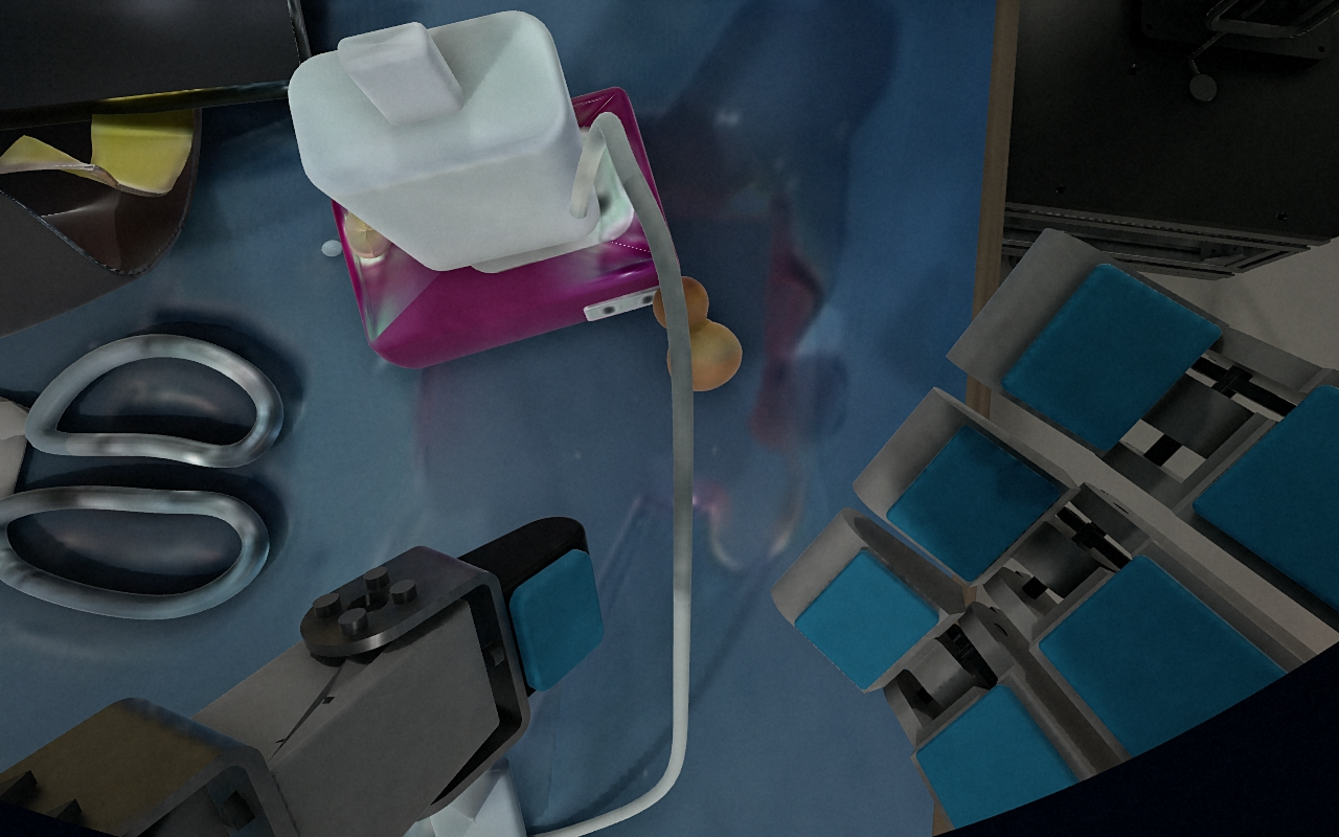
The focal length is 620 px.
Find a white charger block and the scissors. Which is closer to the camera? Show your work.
White charger block: at (440, 104), depth ≈ 12.0 cm
Scissors: at (30, 425), depth ≈ 19.8 cm
Compare the depths: 12.0 < 19.8
Closer: white charger block
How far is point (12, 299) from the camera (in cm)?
15.1
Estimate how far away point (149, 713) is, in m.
0.075
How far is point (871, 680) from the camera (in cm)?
12.0
